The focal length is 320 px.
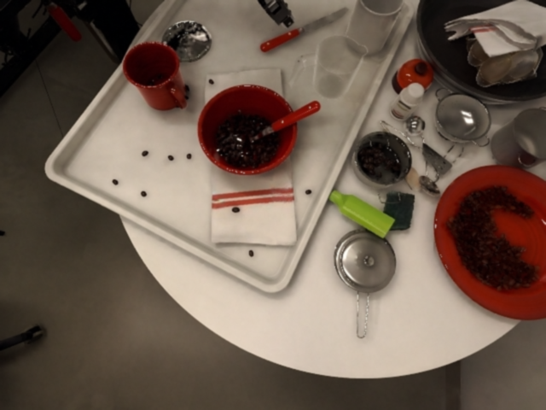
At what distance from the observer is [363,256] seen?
19.75 inches

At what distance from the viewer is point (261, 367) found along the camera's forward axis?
1147 millimetres

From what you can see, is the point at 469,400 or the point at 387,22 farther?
the point at 469,400

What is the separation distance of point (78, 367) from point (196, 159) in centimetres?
103.3

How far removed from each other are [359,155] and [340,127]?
66 mm

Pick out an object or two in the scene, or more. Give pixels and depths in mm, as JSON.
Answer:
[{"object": "red handled knife", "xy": [270, 43], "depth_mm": 622}, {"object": "red plate", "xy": [528, 186], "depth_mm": 559}, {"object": "beans", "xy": [488, 222], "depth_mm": 549}]

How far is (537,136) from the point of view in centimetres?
58.5

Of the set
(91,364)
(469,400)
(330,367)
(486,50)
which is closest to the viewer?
(330,367)

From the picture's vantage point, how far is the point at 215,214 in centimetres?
53.5

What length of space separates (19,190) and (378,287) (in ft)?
4.762

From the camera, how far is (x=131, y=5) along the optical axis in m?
1.545

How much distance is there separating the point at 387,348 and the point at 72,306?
3.822 ft

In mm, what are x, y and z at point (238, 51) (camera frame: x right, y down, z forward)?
(-69, -305, 629)

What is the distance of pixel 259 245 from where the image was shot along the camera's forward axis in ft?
1.741

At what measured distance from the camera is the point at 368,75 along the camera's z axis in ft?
2.046

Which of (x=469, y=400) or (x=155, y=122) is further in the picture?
(x=469, y=400)

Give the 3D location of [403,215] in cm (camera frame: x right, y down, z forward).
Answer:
(22.3, 1.8, 53.9)

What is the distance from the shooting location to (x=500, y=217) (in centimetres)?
56.0
